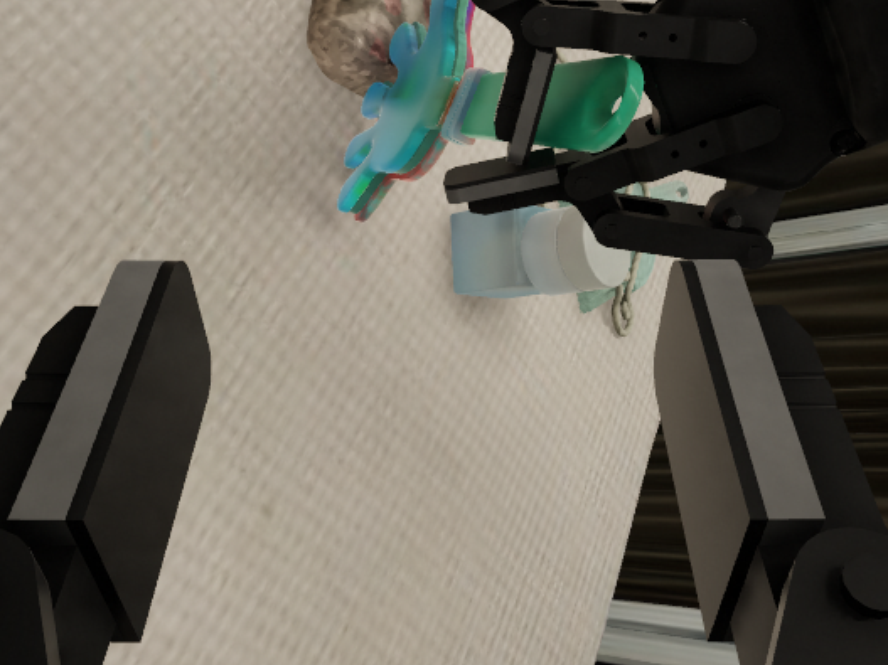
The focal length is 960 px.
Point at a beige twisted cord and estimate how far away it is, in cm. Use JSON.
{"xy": [625, 305], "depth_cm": 70.4}
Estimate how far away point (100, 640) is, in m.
0.091
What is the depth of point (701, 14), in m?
0.287
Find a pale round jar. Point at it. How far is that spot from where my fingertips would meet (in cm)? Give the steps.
Where the fingertips would meet: pixel (430, 326), depth ≈ 11.6 cm
Pale round jar: pixel (540, 271), depth ≈ 54.7 cm
Ahead = object depth − fingertip depth = 54.7 − 11.6 = 43.1 cm
Right of the fingertips ≈ 4.7 cm
Down from the fingertips ≈ -0.9 cm
Distance = √(ahead² + right² + down²) = √(43.1² + 4.7² + (-0.9)²) = 43.4 cm
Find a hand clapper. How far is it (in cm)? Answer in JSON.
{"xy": [408, 108], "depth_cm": 44.3}
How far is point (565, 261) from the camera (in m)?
0.534
